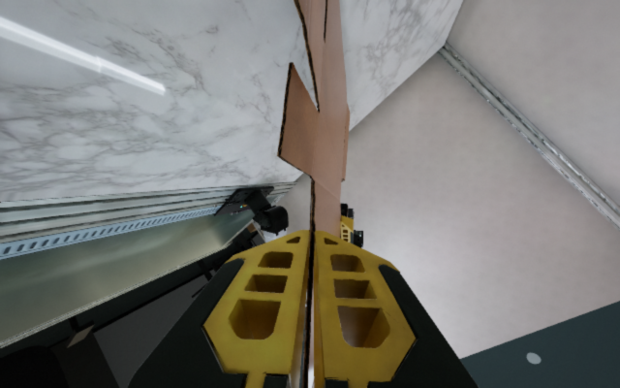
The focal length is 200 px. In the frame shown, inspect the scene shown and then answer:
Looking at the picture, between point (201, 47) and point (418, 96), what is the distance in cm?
78.8

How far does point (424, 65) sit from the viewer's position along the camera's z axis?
0.751 meters

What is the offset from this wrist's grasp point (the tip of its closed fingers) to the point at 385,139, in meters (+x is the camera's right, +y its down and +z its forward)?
(0.300, -0.239, 0.719)

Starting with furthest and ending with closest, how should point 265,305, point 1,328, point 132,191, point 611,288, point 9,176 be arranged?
point 611,288
point 1,328
point 132,191
point 9,176
point 265,305

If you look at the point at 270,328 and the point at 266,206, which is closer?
the point at 270,328

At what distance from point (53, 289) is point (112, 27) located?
55.2 cm

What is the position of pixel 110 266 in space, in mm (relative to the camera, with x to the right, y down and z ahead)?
(-475, 172, 486)

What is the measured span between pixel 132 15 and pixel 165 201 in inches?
12.86

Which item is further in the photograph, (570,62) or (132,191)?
(570,62)

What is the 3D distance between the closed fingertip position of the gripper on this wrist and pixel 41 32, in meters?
0.235

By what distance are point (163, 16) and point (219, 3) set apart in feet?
0.171

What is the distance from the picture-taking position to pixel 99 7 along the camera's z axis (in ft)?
0.492

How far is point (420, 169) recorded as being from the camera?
30.85 inches

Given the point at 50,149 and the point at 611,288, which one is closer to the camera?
the point at 50,149

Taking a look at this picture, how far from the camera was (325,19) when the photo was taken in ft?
0.486

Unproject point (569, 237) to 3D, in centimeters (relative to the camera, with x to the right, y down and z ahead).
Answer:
(82.9, 13.8, 65.3)

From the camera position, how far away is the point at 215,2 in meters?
0.191

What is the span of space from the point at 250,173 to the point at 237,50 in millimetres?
331

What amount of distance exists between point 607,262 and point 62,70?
49.05 inches

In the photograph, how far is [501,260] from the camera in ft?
2.360

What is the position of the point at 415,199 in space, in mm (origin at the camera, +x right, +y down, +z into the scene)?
(412, 21, 799)

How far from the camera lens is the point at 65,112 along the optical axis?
0.618 feet

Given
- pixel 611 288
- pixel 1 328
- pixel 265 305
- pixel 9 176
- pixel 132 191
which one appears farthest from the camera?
pixel 611 288

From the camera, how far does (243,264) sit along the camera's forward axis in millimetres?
65

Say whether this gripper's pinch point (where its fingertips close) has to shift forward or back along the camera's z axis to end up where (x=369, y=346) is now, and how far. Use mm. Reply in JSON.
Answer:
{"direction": "back", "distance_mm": 42}

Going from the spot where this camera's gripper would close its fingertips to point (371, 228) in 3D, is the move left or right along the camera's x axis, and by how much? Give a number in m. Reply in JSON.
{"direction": "right", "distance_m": 0.260}

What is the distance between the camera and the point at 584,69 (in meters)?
0.419
